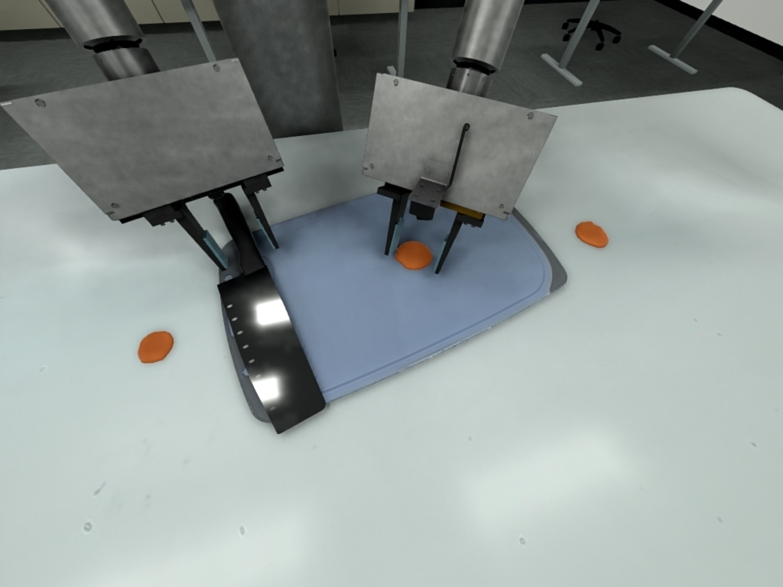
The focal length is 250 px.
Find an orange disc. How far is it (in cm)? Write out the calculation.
Pixel: (407, 257)
Opposite edges: (402, 243), (425, 267)
Size in the image = sqrt((425 - 402)**2 + (267 - 243)**2) = 33 px
Real size ~ 4.4 cm
Depth = focal length * real size / size in the image = 250 * 4.4 / 33 = 33.3 cm
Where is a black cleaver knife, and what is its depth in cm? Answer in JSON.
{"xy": [262, 340], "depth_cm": 25.8}
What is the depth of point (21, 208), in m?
0.340
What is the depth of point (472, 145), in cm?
21.8
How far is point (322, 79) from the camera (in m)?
0.408
